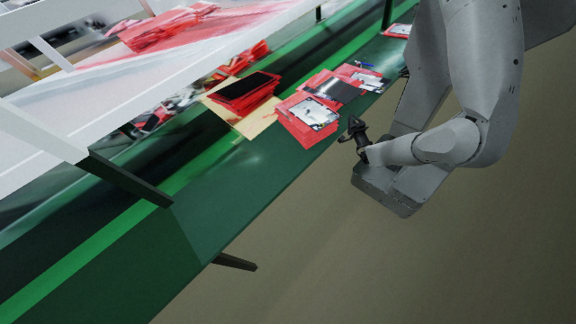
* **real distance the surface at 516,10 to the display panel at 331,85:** 78.1 centimeters
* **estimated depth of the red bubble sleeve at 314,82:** 114.9 centimeters
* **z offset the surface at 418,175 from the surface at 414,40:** 40.5 centimeters
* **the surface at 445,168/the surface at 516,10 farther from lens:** The surface at 445,168
